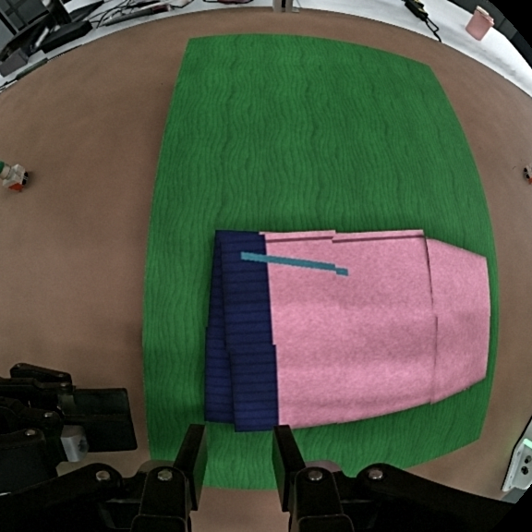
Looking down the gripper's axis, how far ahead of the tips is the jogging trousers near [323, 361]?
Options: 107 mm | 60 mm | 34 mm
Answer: 60 mm
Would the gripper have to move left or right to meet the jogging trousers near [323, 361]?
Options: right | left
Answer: right
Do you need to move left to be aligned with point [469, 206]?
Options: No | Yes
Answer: No
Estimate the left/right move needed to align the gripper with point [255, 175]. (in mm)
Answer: 12 mm right
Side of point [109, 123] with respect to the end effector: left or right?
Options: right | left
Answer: left
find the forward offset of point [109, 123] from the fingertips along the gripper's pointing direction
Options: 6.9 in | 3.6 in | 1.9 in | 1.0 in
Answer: 6.9 in
